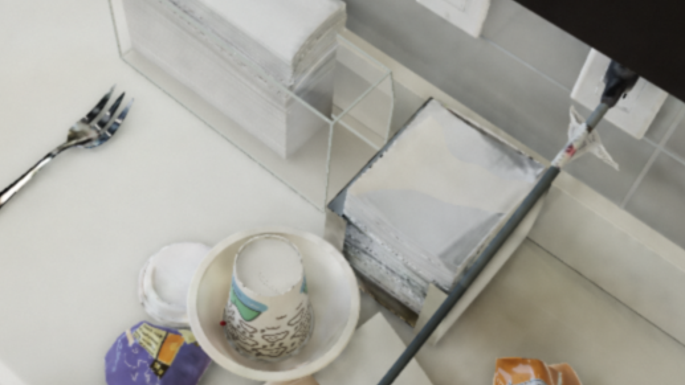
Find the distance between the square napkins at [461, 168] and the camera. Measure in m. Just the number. 0.836
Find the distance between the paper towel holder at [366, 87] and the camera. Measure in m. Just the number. 0.943
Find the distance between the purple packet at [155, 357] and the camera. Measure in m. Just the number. 0.821
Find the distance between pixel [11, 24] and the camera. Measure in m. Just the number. 1.063
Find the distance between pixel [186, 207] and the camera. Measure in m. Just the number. 0.950
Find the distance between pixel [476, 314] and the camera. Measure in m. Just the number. 0.907
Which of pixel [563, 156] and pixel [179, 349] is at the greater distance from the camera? pixel [179, 349]
